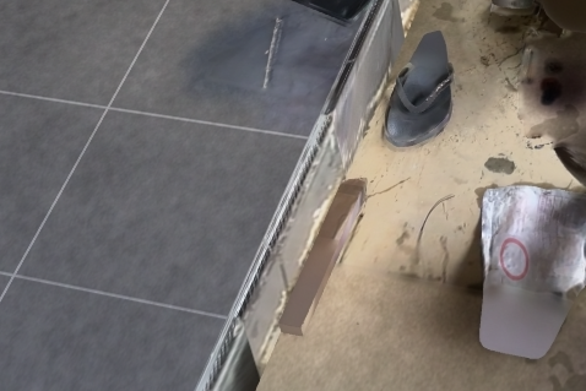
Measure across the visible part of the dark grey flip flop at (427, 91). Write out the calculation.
True span ≈ 11.1 cm
Opposite edges: (396, 81), (452, 100)
Apparent span = √((452 - 396)² + (100 - 81)²) = 59 px
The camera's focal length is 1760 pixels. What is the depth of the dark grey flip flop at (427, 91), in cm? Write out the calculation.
Depth = focal length · true span / apparent span = 1760 · 11.1 / 59 = 331.1 cm
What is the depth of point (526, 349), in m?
2.86
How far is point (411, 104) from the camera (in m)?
3.29
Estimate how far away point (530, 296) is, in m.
2.94
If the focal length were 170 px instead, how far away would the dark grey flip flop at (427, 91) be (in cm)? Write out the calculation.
Depth = focal length · true span / apparent span = 170 · 11.1 / 59 = 32.0 cm
